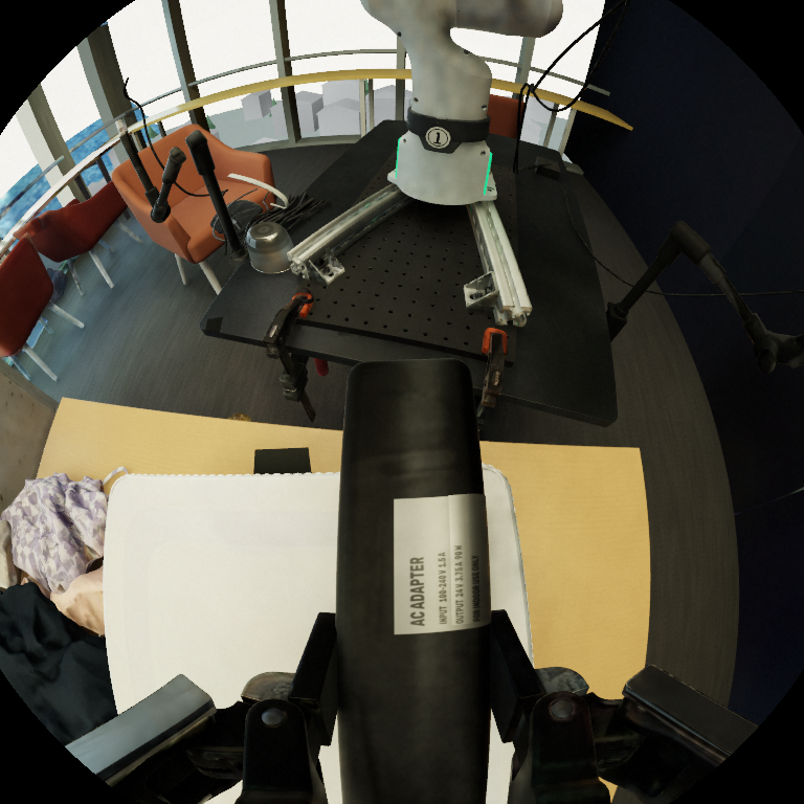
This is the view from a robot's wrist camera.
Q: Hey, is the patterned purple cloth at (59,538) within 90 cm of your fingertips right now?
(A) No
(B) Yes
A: (B)
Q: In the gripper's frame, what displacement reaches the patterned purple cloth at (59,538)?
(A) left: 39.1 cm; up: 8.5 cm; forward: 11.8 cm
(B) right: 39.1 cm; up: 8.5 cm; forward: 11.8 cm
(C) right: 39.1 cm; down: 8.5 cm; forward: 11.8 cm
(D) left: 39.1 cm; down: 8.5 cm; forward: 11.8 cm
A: (D)
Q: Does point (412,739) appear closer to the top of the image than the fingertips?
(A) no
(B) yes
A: (A)
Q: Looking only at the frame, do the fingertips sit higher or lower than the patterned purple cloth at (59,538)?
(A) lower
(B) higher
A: (A)
